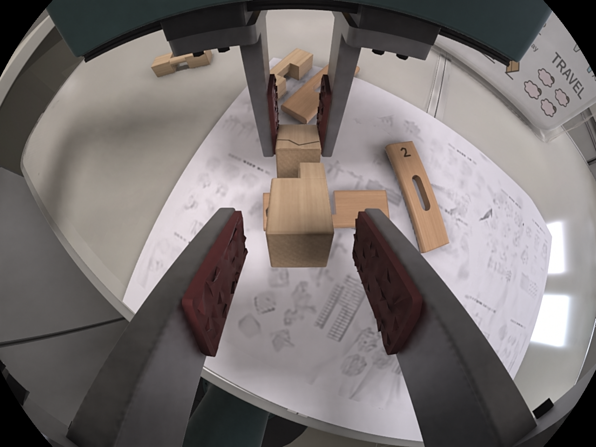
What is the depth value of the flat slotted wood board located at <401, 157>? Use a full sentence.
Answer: In this image, the depth of the flat slotted wood board located at <401, 157> is roughly 16.9 cm.
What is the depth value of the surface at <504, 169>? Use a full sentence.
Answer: In this image, the depth of the surface at <504, 169> is roughly 18.5 cm.
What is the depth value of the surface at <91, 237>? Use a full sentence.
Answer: In this image, the depth of the surface at <91, 237> is roughly 16.4 cm.
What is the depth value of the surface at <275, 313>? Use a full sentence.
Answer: In this image, the depth of the surface at <275, 313> is roughly 15.6 cm.
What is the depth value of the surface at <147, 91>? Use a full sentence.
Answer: In this image, the depth of the surface at <147, 91> is roughly 19.5 cm.
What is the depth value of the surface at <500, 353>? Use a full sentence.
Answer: In this image, the depth of the surface at <500, 353> is roughly 14.4 cm.
